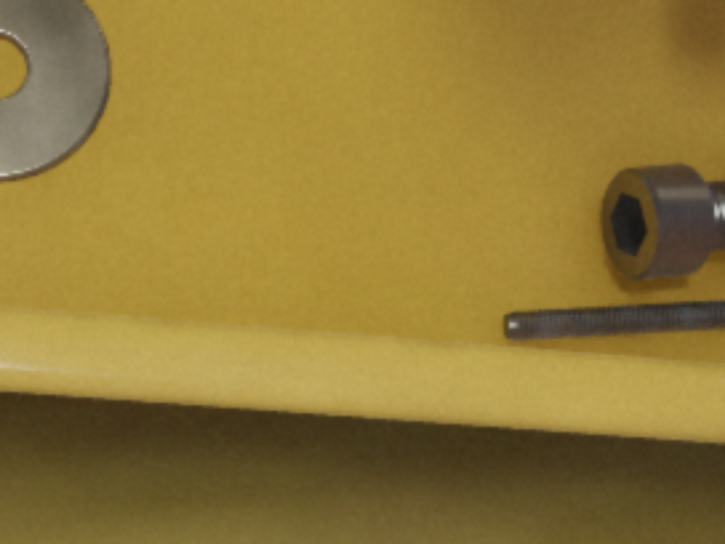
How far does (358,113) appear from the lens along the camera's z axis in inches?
6.68

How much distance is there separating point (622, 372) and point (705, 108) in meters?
0.08

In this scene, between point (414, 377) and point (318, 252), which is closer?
point (414, 377)

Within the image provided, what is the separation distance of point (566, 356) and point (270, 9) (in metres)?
0.08

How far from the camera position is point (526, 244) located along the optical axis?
0.557 ft

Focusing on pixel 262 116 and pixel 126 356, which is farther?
pixel 262 116

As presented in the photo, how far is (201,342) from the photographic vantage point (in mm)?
97

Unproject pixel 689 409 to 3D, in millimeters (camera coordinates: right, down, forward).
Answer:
(21, 9, 103)

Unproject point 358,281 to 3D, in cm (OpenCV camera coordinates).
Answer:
(0.0, 0.1, 16.5)

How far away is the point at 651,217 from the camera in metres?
0.16

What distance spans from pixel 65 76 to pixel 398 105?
0.04m

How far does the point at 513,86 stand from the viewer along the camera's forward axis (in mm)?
174

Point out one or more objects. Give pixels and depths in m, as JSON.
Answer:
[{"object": "dark grey bolt", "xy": [681, 222], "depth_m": 0.161}]

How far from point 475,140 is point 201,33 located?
0.03 m

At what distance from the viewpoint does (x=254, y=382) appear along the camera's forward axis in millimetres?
98

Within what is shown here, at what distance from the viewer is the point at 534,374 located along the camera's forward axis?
0.10m

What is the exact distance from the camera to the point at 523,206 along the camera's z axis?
0.17m
